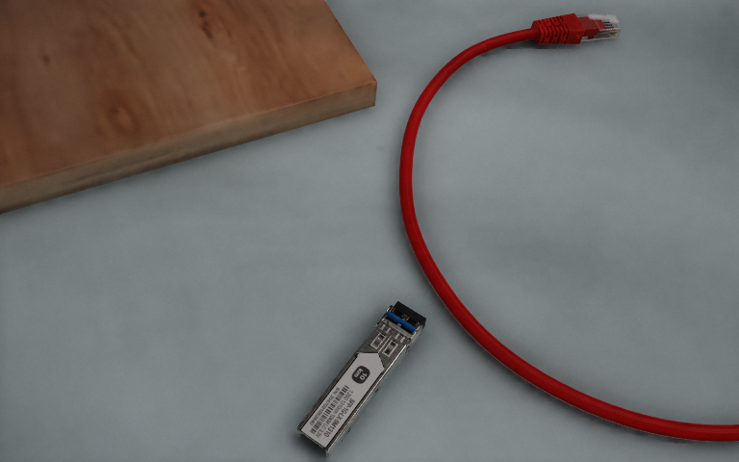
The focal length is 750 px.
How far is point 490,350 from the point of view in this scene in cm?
27.0

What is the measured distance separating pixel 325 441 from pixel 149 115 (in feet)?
0.51

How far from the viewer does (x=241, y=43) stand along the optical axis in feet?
1.12

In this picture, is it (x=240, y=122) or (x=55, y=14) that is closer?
(x=240, y=122)

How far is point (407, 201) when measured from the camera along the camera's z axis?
30.5cm

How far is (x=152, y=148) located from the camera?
12.06 inches

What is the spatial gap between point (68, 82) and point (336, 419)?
188 mm

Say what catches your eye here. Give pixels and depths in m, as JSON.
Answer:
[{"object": "red lead plug", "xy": [583, 28], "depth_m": 0.371}, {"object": "red ethernet cable", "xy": [478, 334], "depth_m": 0.272}, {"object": "silver small module", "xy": [394, 345], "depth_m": 0.263}]

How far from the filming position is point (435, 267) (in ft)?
0.94

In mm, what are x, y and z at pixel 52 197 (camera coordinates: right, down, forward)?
(-128, -13, 303)

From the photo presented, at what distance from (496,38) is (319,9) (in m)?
0.09

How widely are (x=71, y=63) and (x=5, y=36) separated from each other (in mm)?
37

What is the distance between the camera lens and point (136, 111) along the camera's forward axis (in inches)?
12.38

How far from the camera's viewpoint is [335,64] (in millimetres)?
338

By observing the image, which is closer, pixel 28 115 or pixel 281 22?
pixel 28 115

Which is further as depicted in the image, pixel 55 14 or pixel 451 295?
pixel 55 14

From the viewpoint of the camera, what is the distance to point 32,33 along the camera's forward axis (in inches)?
13.36

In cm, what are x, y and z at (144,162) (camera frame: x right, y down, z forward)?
(-9.2, -2.8, 31.0)
